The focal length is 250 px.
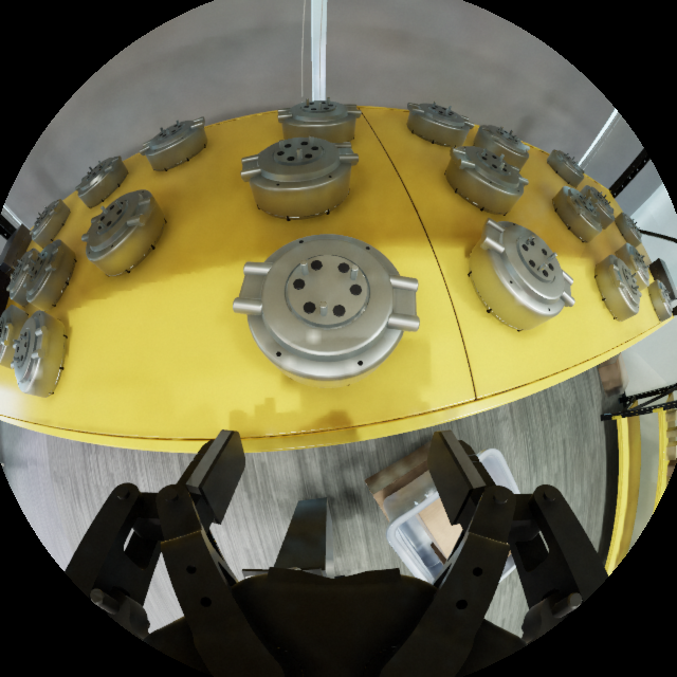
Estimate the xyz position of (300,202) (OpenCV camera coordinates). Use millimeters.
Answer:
(-30, -110, 178)

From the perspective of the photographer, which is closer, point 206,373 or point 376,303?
point 376,303

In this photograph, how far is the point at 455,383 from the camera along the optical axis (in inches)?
6.35

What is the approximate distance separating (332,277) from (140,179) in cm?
37.4

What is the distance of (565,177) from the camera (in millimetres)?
288

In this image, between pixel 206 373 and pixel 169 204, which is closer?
pixel 206 373

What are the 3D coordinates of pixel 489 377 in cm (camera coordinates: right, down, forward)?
(11.4, 2.9, 16.3)

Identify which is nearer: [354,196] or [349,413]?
[349,413]

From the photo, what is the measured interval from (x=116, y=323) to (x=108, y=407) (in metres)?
0.077

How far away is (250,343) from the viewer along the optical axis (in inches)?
6.48

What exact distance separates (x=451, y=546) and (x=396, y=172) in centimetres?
104.4

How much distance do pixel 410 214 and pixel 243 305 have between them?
0.176 meters

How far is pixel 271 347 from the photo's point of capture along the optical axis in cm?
12.6

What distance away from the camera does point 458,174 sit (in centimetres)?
20.6

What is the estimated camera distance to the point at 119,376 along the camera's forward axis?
15.0cm

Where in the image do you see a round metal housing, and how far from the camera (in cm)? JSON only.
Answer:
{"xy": [337, 304], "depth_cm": 12.5}

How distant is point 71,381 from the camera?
143mm

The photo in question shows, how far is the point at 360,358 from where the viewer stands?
12.6 centimetres
